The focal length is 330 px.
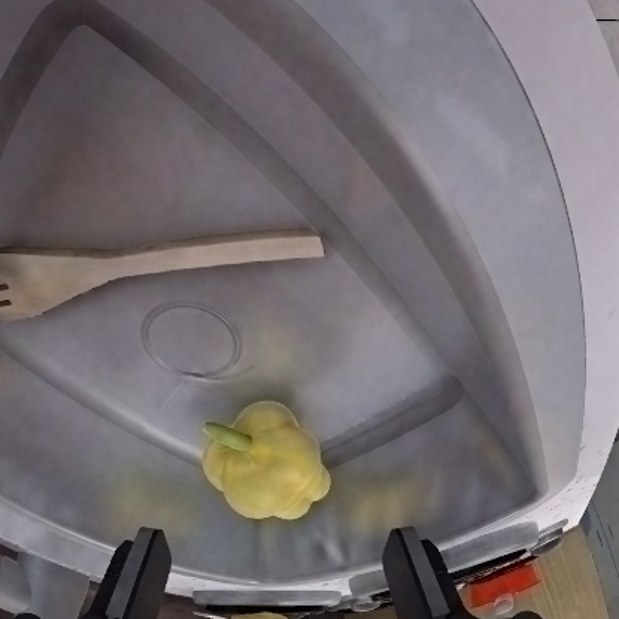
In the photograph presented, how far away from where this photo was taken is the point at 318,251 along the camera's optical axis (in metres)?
0.096

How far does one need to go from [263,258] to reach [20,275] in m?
0.092

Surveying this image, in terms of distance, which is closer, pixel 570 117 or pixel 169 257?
pixel 570 117

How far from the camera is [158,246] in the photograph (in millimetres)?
93

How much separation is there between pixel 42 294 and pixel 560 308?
14.3 centimetres

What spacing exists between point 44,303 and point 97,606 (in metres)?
0.105

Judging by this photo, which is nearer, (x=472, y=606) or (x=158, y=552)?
(x=158, y=552)

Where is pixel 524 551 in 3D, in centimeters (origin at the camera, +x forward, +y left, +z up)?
(13.6, -13.6, -14.1)

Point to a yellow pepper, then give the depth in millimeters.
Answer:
[237,454], 118 millimeters

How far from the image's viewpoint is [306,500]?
0.143 meters

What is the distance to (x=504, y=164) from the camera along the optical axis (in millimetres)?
25

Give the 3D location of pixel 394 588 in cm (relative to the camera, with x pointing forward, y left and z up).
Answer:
(7.9, -3.0, -8.9)

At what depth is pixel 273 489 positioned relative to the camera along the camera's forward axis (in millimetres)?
108

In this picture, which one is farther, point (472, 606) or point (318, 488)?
point (472, 606)

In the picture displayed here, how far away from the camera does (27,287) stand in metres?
0.093

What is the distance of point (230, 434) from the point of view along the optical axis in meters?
0.115

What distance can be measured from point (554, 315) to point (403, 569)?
8.6 centimetres

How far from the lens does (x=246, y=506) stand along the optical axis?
0.349 ft

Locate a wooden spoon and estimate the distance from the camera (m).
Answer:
(58,273), 0.090 m
